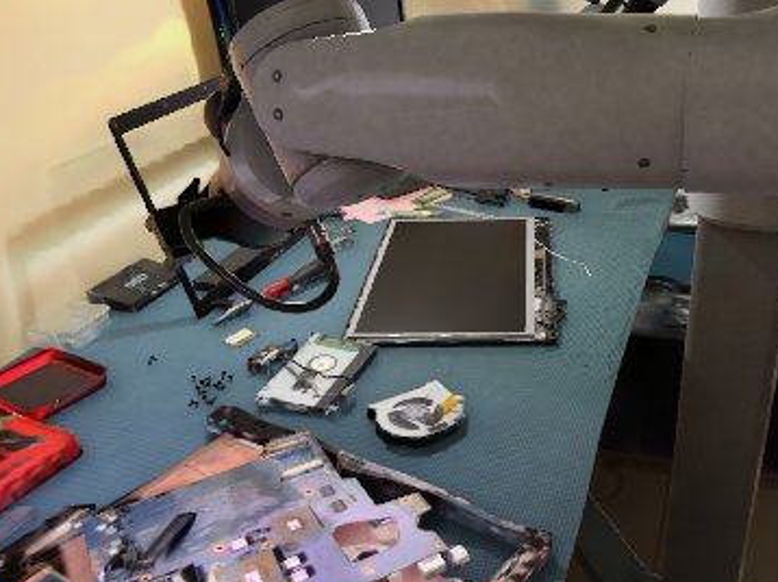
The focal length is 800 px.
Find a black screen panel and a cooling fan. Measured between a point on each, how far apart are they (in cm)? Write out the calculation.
Black screen panel: pixel (418, 276), depth ≈ 93.0 cm
Cooling fan: pixel (407, 424), depth ≈ 67.8 cm
Gap across the image ≈ 14.6 cm
Depth gap = 93.0 - 67.8 = 25.2 cm
Total distance = √(gap across the image² + depth gap²) = √(14.6² + 25.2²) = 29.1 cm
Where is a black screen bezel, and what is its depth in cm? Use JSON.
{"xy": [129, 118], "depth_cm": 81.3}
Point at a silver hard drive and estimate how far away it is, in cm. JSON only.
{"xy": [314, 355], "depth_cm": 77.9}
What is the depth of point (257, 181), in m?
0.473
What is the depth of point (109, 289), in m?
0.908
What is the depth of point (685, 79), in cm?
35.4
